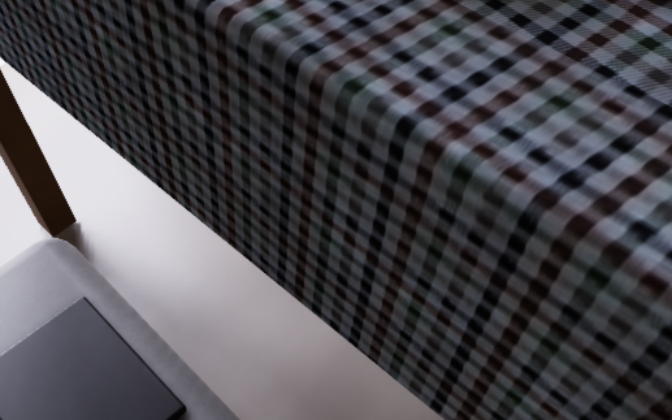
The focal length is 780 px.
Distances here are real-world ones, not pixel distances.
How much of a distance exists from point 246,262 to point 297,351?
0.572 ft

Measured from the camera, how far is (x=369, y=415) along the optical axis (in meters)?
0.998

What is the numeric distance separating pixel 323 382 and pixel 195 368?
176 millimetres

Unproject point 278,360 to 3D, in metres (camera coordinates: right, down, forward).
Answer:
(-0.078, 0.206, 1.055)

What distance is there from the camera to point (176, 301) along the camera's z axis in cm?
112.5

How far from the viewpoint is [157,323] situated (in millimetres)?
1103

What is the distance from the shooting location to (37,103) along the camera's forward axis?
1415 millimetres

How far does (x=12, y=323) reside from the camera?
879 mm

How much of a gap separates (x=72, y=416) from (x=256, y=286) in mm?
387

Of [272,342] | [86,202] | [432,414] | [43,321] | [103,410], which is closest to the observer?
[103,410]

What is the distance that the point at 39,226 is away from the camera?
4.028 ft

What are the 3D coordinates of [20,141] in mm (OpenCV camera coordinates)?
(-438, -95, 1069)

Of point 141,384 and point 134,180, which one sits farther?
point 134,180

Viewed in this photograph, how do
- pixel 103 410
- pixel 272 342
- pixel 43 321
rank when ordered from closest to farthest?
pixel 103 410 < pixel 43 321 < pixel 272 342

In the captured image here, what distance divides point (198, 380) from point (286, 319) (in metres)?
0.269

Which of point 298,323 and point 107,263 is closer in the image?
point 298,323

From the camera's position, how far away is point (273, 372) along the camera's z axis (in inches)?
41.10

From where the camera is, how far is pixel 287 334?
1.080m

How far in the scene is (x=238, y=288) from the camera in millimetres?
1134

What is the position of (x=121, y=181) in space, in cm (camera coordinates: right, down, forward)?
(-35.6, -4.7, 128.1)

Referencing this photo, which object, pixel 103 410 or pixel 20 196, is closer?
pixel 103 410

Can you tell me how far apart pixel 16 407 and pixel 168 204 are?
0.493 metres

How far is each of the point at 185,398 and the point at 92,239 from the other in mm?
477
